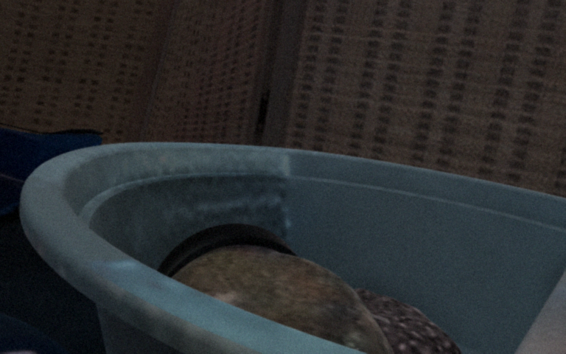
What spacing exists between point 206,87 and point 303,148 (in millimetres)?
263

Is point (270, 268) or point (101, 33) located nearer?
point (270, 268)

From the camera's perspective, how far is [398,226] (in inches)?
11.76

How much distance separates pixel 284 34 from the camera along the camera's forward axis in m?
0.577

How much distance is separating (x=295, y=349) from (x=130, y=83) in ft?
3.377

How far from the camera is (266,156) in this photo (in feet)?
0.942

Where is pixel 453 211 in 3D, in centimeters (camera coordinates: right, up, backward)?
(9.4, -1.9, -29.3)

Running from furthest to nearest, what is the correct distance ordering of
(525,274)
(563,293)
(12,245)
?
1. (12,245)
2. (525,274)
3. (563,293)

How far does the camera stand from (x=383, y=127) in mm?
535

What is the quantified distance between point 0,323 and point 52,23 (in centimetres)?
99.3

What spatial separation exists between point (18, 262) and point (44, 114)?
0.784m

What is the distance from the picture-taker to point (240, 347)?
0.072m

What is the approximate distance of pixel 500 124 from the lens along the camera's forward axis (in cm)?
48.7

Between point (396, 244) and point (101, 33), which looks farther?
point (101, 33)

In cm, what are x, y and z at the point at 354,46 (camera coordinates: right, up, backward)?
(7.4, 13.4, -54.3)

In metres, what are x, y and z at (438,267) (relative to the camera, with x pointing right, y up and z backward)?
(0.086, -0.050, -0.291)

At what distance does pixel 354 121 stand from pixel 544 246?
30.2cm

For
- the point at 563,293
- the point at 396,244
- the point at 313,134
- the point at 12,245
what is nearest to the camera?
the point at 563,293

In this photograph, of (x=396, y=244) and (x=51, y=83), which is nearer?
(x=396, y=244)

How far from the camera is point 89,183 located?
180mm

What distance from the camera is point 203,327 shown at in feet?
0.248

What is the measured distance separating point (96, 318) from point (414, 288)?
0.169 m

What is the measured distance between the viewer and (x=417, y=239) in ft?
0.972
